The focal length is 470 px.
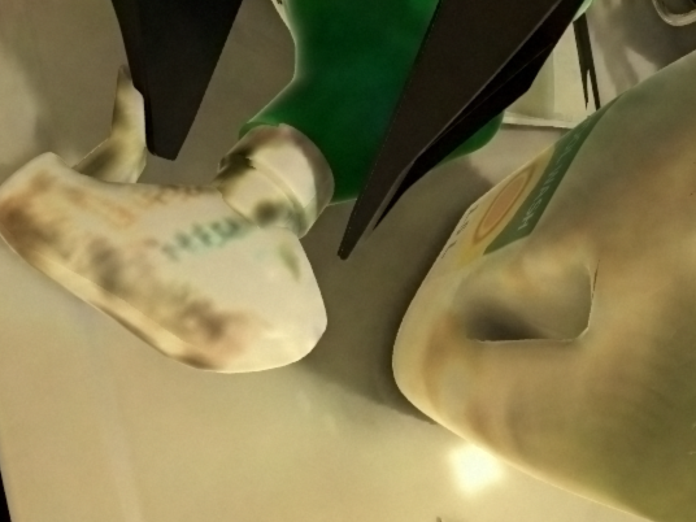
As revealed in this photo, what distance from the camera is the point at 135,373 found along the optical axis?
0.208 m

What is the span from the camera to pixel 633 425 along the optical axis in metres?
0.085

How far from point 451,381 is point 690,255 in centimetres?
8.3

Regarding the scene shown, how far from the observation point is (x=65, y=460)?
7.70 inches

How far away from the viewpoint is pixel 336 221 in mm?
233

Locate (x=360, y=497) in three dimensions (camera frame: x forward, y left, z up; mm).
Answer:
(211, -7, -108)

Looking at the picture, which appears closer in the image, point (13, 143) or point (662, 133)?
point (662, 133)

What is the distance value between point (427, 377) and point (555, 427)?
0.059m

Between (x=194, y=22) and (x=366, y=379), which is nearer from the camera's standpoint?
(x=194, y=22)

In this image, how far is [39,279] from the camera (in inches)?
8.15

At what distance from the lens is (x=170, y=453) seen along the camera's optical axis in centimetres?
20.3

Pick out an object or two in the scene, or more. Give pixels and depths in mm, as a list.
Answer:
- white bottle [651, 392]: 82 mm

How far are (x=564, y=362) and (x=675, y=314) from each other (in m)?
0.027

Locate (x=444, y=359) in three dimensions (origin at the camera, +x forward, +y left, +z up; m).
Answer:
(0.150, -0.032, -0.032)

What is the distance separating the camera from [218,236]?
0.387 ft

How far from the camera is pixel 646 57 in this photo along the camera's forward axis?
0.918 ft

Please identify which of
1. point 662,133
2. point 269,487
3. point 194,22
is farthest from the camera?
point 269,487

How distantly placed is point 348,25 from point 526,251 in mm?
97
